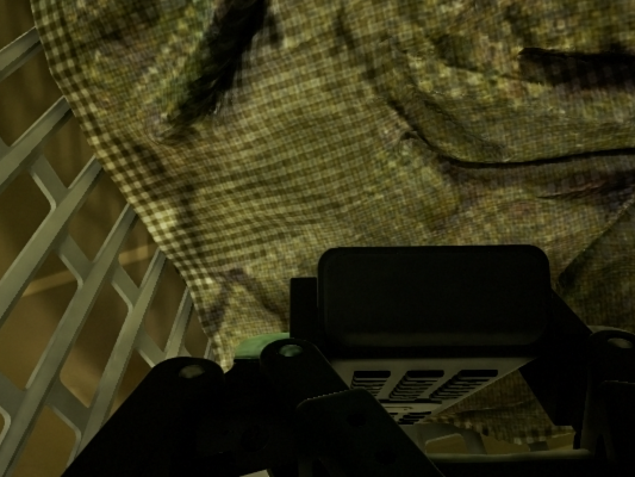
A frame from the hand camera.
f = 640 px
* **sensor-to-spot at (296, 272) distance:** 0.31 m
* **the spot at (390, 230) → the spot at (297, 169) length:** 0.05 m
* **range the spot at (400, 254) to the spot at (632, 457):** 0.06 m
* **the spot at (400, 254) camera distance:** 0.14 m
